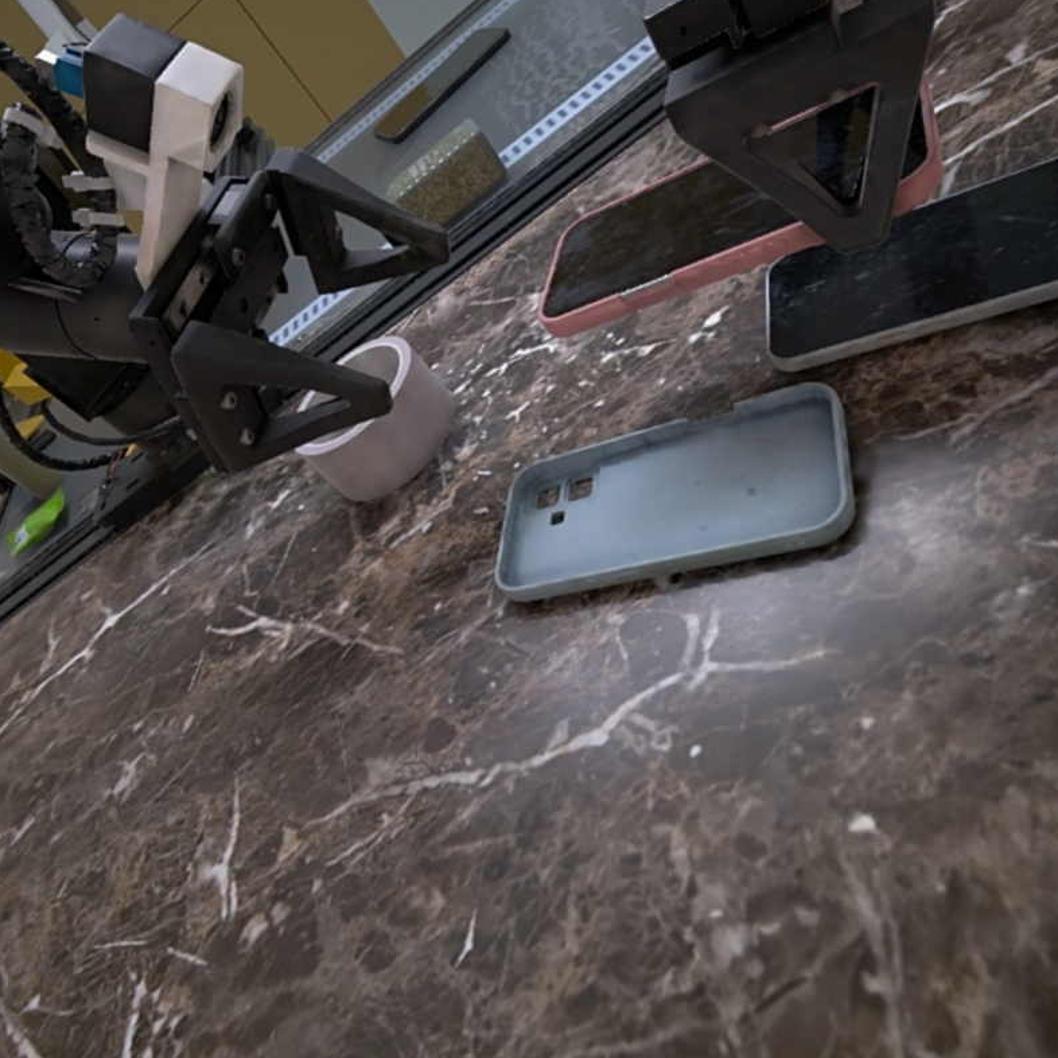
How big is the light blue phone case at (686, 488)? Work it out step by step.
Actual span: about 15.4 cm
Opposite edges: (503, 523), (849, 457)
Span in pixels = sqrt((849 - 503)^2 + (523 - 457)^2) = 352 px
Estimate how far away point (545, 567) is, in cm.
37.1
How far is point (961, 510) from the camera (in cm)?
27.8
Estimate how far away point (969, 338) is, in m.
0.316
